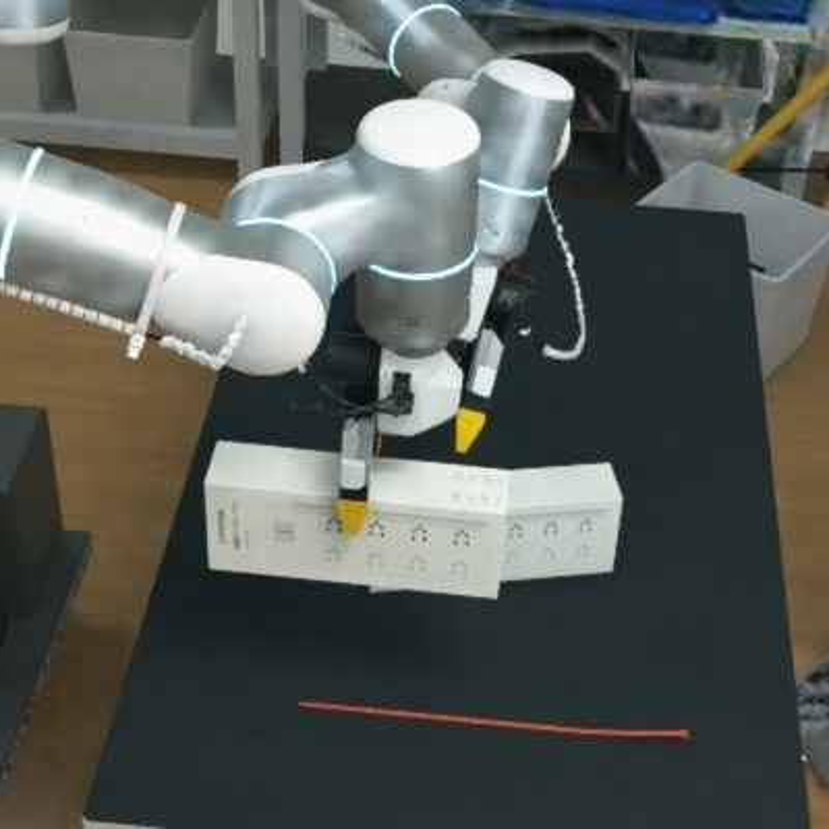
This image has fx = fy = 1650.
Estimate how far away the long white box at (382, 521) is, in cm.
152.9
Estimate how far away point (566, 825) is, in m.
1.608
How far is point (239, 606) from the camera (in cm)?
181.3
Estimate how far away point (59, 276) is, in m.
1.218
